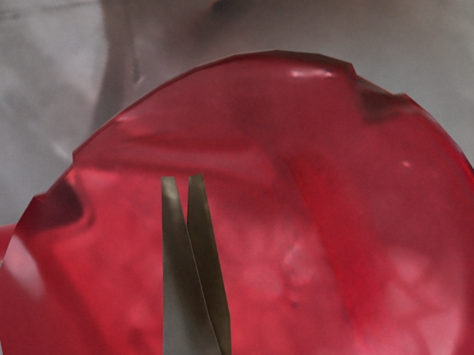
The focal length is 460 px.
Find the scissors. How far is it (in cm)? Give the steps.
Location: (195, 261)
Edges: (162, 264), (220, 263)
Size in pixels = √((220 − 162)² + (264 − 263)²) = 58 px
True size ≈ 1.7 cm
Distance from the camera = focal length × true size ÷ size in pixels = 460 × 1.7 ÷ 58 = 13.5 cm
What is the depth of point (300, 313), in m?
0.322
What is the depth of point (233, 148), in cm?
32.1
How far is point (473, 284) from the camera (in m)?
0.313
